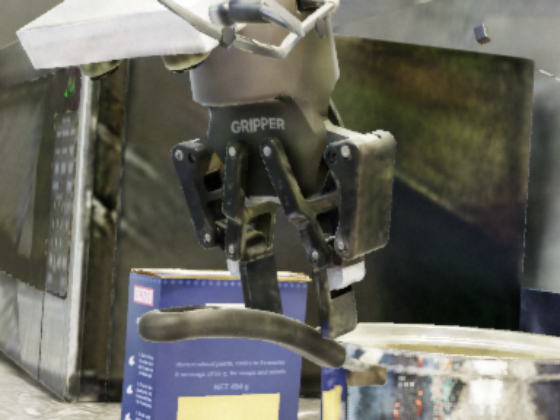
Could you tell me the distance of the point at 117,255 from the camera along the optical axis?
965 millimetres

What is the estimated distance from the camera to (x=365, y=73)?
3.469 feet

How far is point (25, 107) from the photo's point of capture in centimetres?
116.6

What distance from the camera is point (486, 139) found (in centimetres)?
111.5

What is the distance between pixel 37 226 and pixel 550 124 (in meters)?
0.566

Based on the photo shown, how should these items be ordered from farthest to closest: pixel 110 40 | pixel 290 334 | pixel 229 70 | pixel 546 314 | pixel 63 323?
1. pixel 546 314
2. pixel 63 323
3. pixel 290 334
4. pixel 229 70
5. pixel 110 40

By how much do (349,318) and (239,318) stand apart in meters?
0.061

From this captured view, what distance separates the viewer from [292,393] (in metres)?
0.744

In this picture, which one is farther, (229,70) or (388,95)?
(388,95)

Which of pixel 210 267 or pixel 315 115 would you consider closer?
pixel 315 115

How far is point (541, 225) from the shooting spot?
1.241 m

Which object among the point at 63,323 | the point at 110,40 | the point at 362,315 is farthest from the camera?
the point at 362,315

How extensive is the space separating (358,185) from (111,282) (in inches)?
18.92

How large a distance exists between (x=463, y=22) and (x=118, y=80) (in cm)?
58.6

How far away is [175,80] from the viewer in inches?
38.60

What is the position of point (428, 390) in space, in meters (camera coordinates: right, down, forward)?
(0.080, 0.097, 0.606)

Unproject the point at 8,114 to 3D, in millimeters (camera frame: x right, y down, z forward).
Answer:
(-301, -106, 1250)

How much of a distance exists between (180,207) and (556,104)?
1.562 feet

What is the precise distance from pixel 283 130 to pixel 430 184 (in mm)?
559

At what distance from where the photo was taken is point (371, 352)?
618 millimetres

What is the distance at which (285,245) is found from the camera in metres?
1.027

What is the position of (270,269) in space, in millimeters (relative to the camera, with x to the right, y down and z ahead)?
(-5, 32, 607)
